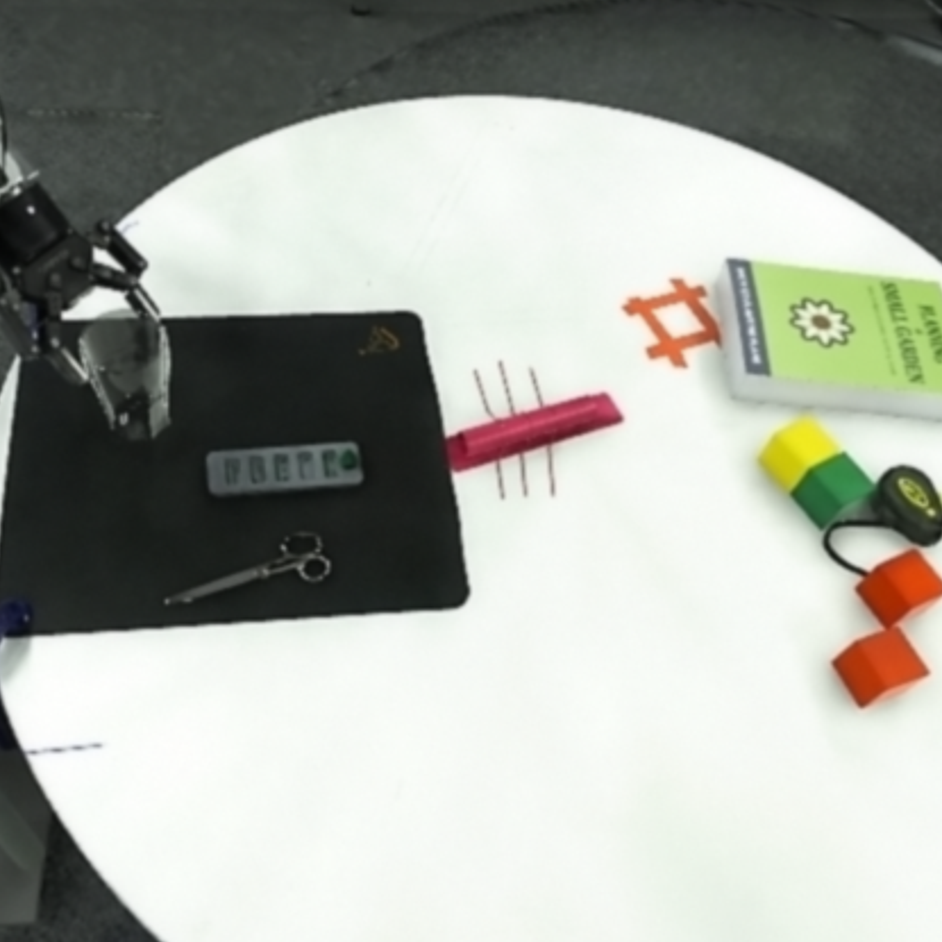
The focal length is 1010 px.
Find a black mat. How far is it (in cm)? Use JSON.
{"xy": [116, 495], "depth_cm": 97.4}
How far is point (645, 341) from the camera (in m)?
1.15
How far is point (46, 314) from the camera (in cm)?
91.3
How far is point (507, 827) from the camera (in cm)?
83.5
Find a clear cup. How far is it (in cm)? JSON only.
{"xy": [130, 402], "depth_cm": 94.7}
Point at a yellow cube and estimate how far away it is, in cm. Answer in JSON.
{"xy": [781, 461], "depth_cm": 103.9}
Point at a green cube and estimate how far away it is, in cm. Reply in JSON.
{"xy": [825, 498], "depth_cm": 100.5}
